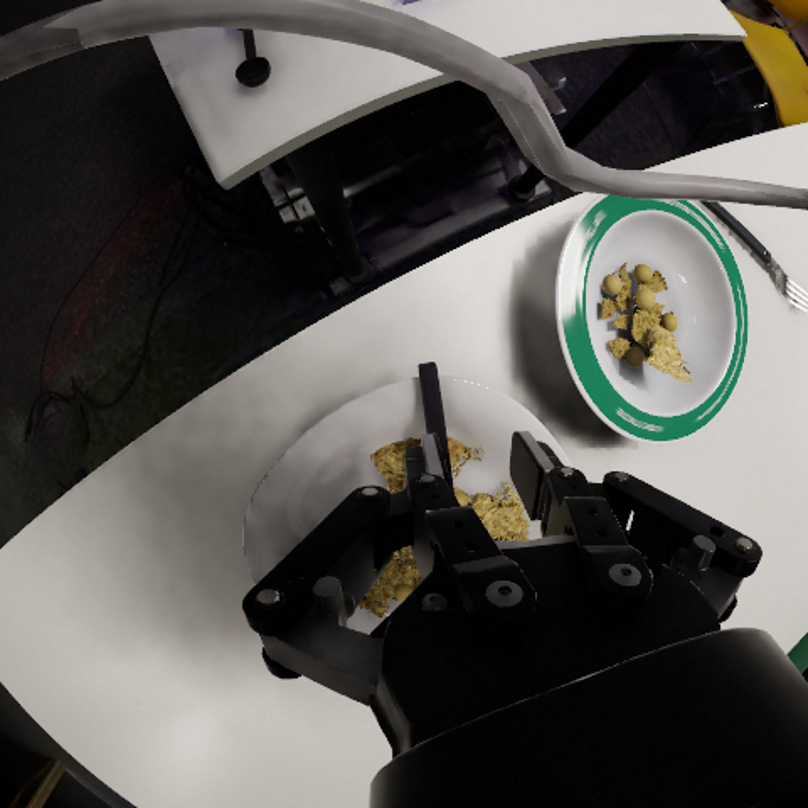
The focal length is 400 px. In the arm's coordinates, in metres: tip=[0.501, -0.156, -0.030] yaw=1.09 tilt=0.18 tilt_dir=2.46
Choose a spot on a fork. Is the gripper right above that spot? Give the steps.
Fork: at (716, 212)
Where the gripper would land: (451, 424)
Gap right in the picture ≈ 0.240 m
Gap up in the picture ≈ 0.163 m
Picture right, in the arm's axes = (cos(yaw), sin(yaw)) = (cos(1.09), sin(1.09)) = (0.462, 0.887)
Picture up, in the arm's axes = (-sin(yaw), cos(yaw)) = (-0.887, 0.462)
Move = gap right * picture right + gap up * picture up = 0.240 * (0.462, 0.887) + 0.163 * (-0.887, 0.462) = (-0.034, 0.288) m
New position = tip + move = (0.501, -0.156) + (-0.034, 0.288) = (0.467, 0.132) m
Length of the move = sqrt((-0.034)^2 + 0.288^2) = 0.290 m
Lined up (within 0.02 m)? 0.290 >= 0.02, so no
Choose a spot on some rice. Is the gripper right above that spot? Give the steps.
Rice: at (665, 356)
Where the gripper would land: (451, 424)
Gap right in the picture ≈ 0.136 m
Gap up in the picture ≈ 0.040 m
Picture right, in the arm's axes = (cos(yaw), sin(yaw)) = (cos(1.09), sin(1.09)) = (0.462, 0.887)
Picture up, in the arm's axes = (-sin(yaw), cos(yaw)) = (-0.887, 0.462)
Move = gap right * picture right + gap up * picture up = 0.136 * (0.462, 0.887) + 0.040 * (-0.887, 0.462) = (0.027, 0.139) m
New position = tip + move = (0.501, -0.156) + (0.027, 0.139) = (0.528, -0.017) m
Length of the move = sqrt(0.027^2 + 0.139^2) = 0.142 m
Lined up (within 0.02 m)? 0.142 >= 0.02, so no
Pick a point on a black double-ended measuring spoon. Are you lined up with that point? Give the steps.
Black double-ended measuring spoon: at (255, 69)
Where the gripper would land: (451, 424)
Gap right in the picture ≈ -0.121 m
Gap up in the picture ≈ 0.243 m
Picture right, in the arm's axes = (cos(yaw), sin(yaw)) = (cos(1.09), sin(1.09)) = (0.462, 0.887)
Picture up, in the arm's axes = (-sin(yaw), cos(yaw)) = (-0.887, 0.462)
Move = gap right * picture right + gap up * picture up = -0.121 * (0.462, 0.887) + 0.243 * (-0.887, 0.462) = (-0.271, 0.005) m
New position = tip + move = (0.501, -0.156) + (-0.271, 0.005) = (0.230, -0.151) m
Length of the move = sqrt((-0.271)^2 + 0.005^2) = 0.271 m
Lined up (within 0.02 m)? 0.271 >= 0.02, so no
